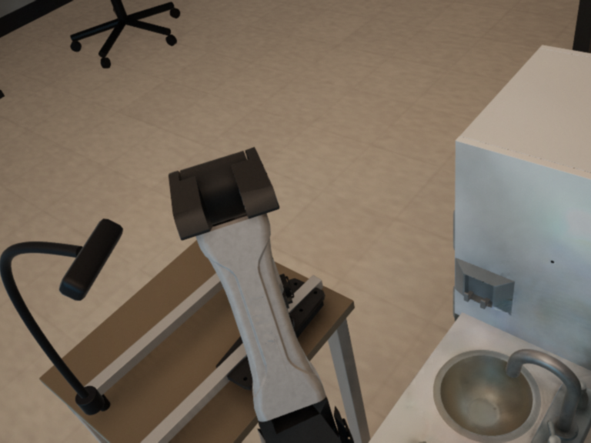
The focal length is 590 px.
Q: Would pixel (250, 260) be farther from the viewpoint than the faucet spout at (570, 376)? Write 1 for yes and 0 for no.
A: 0
Q: closer one? pixel (492, 175) / pixel (228, 278)
A: pixel (228, 278)
Q: If I'm looking through this camera, how far away is pixel (240, 324), in centimetres?
A: 52.5 cm
Q: For this image, determine the depth of pixel (564, 252). Answer in centimetres.
A: 79.9 cm
Q: What's the z-distance of pixel (544, 103) from the camera, in centimetres?
A: 82.6 cm
Q: Tell me the distance from the camera to pixel (530, 348). Answer in centimetres.
A: 96.5 cm
